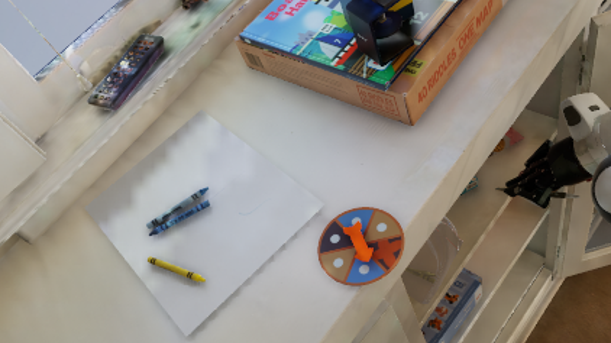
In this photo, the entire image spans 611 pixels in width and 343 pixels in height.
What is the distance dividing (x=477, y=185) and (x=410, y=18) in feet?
1.469

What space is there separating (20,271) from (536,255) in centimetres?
131.4

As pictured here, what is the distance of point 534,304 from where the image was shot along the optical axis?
1502mm

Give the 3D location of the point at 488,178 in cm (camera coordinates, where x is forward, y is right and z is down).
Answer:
(104.4, 35.3, 1.7)

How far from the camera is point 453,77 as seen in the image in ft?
2.293

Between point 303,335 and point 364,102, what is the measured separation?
305 mm

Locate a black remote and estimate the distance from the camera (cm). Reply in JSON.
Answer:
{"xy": [110, 100], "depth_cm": 74.0}

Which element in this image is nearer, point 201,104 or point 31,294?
point 31,294

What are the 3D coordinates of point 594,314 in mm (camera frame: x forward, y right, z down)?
(1486, 809, 405)

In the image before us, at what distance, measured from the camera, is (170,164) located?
30.17 inches

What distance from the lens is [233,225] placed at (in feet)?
2.184

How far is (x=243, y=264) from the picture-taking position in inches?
24.65

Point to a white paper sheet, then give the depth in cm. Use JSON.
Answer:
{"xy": [222, 229], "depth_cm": 66.7}

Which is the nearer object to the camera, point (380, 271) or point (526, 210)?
point (380, 271)

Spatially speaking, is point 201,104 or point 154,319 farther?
point 201,104

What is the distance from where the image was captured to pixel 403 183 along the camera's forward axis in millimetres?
626

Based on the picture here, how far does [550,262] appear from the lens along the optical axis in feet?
4.828

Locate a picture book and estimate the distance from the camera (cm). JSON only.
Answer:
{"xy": [297, 9], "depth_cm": 78.2}

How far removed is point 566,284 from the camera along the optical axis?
156.0 cm

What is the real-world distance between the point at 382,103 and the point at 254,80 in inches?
9.10
